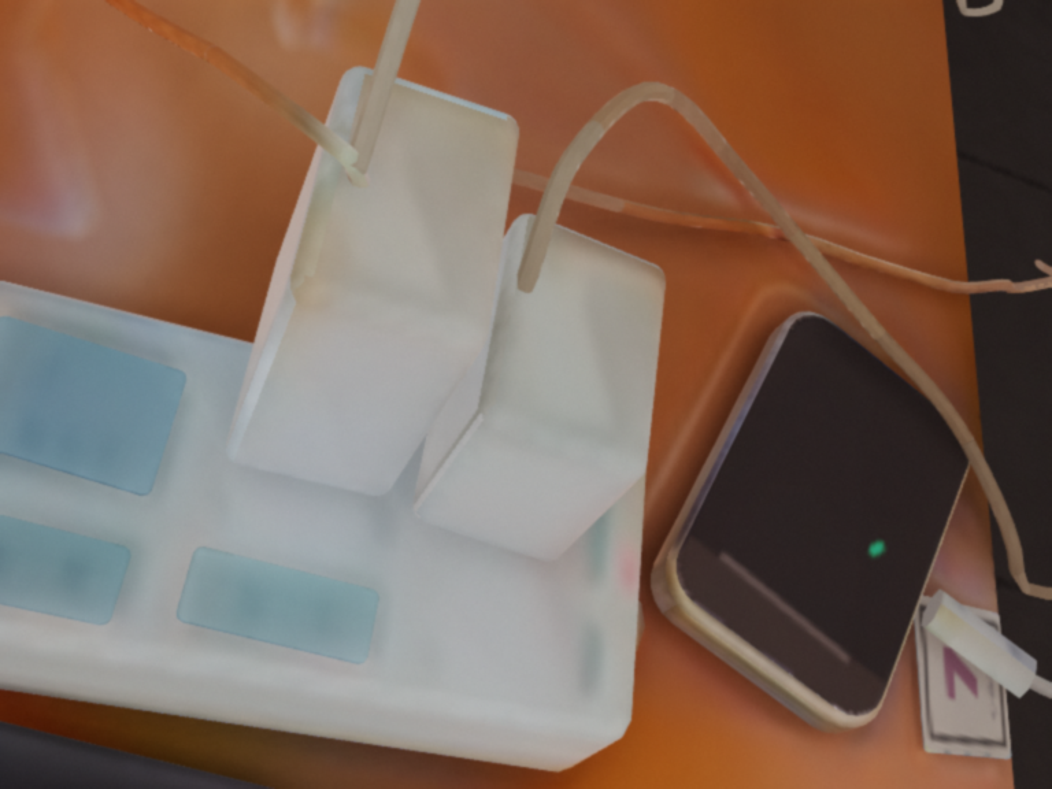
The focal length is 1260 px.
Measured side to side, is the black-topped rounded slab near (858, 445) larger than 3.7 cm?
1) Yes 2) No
1
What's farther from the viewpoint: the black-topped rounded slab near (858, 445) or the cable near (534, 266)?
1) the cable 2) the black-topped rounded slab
2
